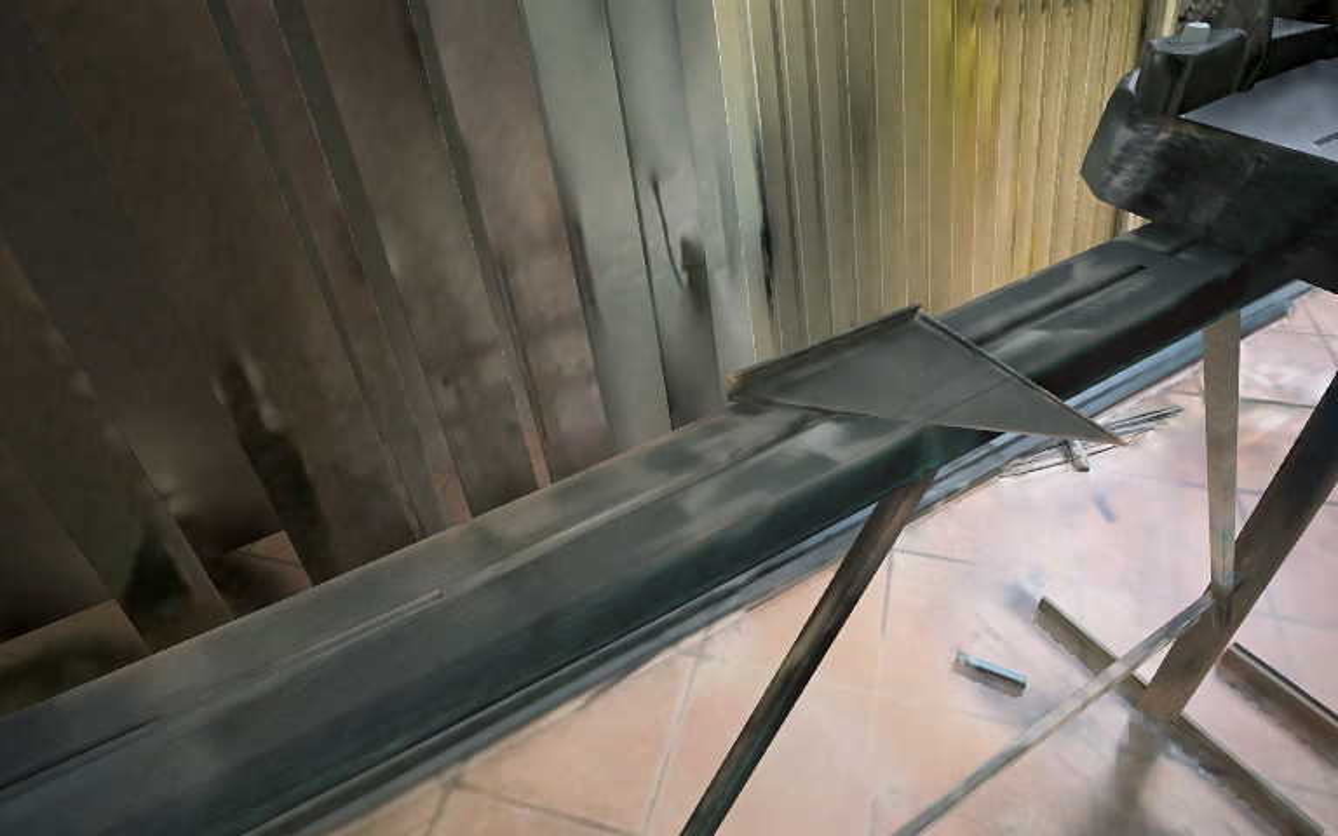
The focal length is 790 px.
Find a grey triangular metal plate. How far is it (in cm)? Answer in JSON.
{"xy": [905, 359], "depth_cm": 38.0}
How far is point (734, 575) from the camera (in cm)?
32.3
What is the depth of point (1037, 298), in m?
0.415
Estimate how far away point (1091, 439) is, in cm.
32.9
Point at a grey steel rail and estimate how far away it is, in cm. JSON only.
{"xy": [345, 640], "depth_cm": 27.9}
